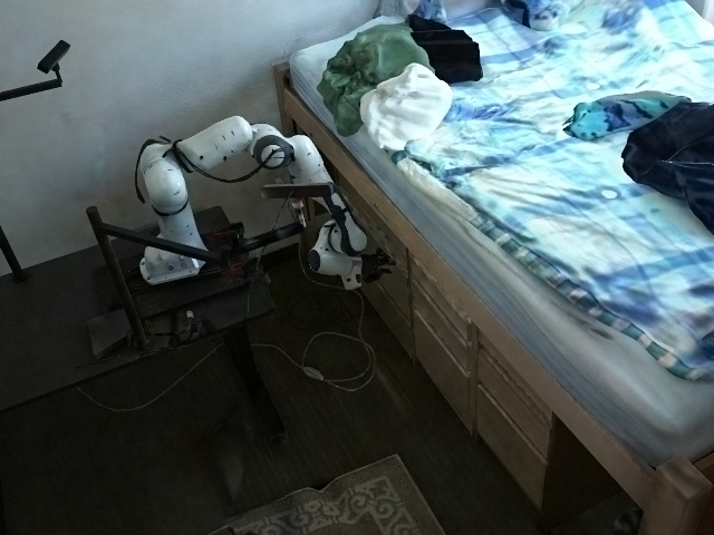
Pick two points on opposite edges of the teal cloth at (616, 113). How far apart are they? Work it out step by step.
True size ~ 34.2 cm
Endpoints: (568, 125), (689, 97)
Size in pixels = sqrt((689 - 568)**2 + (125 - 97)**2) = 124 px
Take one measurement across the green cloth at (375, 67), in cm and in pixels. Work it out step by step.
True size ~ 36.3 cm
Endpoints: (325, 105), (413, 40)
Size in pixels = sqrt((413 - 325)**2 + (105 - 40)**2) = 109 px
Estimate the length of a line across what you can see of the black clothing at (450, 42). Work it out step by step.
True size ~ 15.8 cm
Endpoints: (428, 57), (466, 33)
Size in pixels = sqrt((466 - 428)**2 + (57 - 33)**2) = 45 px
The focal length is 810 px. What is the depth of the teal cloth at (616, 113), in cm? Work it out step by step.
Depth = focal length * true size / size in pixels = 810 * 34.2 / 124 = 223.4 cm
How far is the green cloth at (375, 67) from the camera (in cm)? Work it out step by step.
Depth = focal length * true size / size in pixels = 810 * 36.3 / 109 = 269.8 cm
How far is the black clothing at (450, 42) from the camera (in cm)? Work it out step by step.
Depth = focal length * true size / size in pixels = 810 * 15.8 / 45 = 284.4 cm
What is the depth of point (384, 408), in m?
3.08
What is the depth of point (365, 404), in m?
3.10
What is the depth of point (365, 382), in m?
3.18
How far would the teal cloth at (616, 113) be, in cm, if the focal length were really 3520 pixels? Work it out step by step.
Depth = focal length * true size / size in pixels = 3520 * 34.2 / 124 = 970.8 cm
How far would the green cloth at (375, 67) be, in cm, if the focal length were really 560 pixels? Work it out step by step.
Depth = focal length * true size / size in pixels = 560 * 36.3 / 109 = 186.5 cm
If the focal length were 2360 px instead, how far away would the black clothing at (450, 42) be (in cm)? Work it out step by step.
Depth = focal length * true size / size in pixels = 2360 * 15.8 / 45 = 828.6 cm
